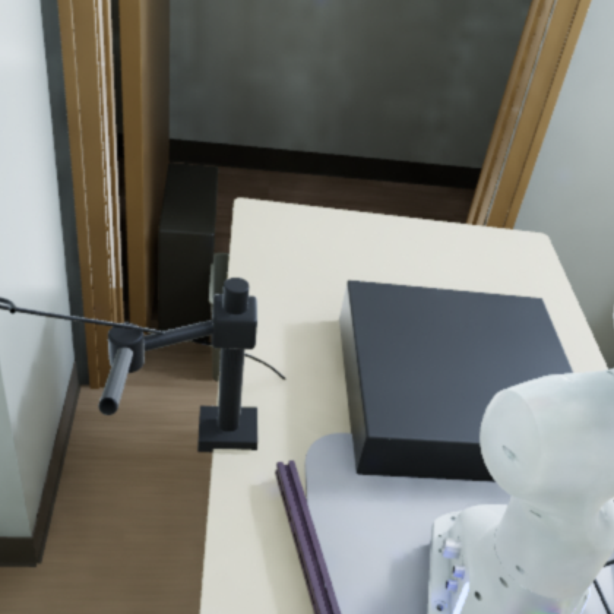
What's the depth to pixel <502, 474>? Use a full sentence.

The z-distance from the camera to pixel <502, 474> is 2.1 feet.

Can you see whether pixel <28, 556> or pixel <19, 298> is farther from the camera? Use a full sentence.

Comparing how far pixel <28, 556> and pixel <19, 298> are from the camera, the farther is pixel <28, 556>.

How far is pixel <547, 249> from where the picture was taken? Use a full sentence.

The picture puts pixel <547, 249> at a depth of 5.5 feet.

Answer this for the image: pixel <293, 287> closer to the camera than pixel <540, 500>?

no

